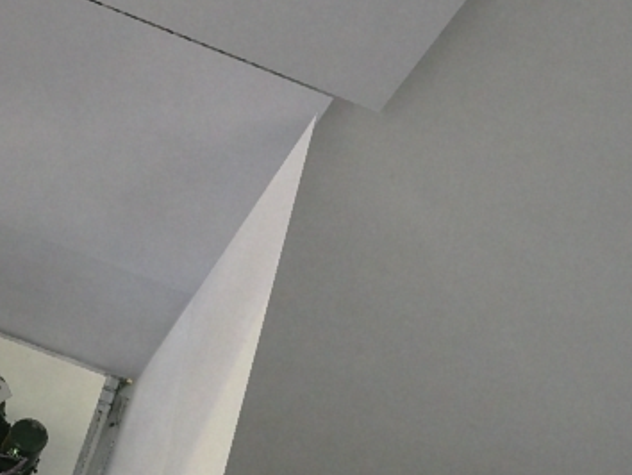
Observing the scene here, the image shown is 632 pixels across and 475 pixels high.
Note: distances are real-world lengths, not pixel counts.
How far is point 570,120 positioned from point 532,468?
3.263 feet

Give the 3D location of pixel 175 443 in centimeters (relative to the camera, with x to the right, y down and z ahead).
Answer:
(-16.2, 23.8, 102.9)

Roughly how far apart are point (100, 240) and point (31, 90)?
314 millimetres

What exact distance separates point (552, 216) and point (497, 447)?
0.741 meters

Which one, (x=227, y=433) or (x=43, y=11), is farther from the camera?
(x=43, y=11)

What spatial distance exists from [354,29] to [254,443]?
1.273 meters

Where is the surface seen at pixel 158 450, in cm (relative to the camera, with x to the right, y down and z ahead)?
(-20.1, 27.1, 113.4)

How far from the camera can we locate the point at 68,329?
1549 millimetres

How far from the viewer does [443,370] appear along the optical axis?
4.850ft

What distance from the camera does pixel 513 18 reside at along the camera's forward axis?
33.28 inches

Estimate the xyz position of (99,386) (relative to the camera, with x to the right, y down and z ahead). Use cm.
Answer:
(-40.2, 27.7, 164.1)

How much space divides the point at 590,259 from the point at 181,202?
1.685 ft

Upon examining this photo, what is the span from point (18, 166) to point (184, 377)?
350 millimetres

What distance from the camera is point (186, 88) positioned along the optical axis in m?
0.955

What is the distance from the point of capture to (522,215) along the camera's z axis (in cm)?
109.5

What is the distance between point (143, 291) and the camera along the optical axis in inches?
54.05

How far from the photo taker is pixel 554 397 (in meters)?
1.486

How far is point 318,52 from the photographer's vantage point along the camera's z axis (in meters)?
0.885

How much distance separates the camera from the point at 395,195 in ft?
3.622
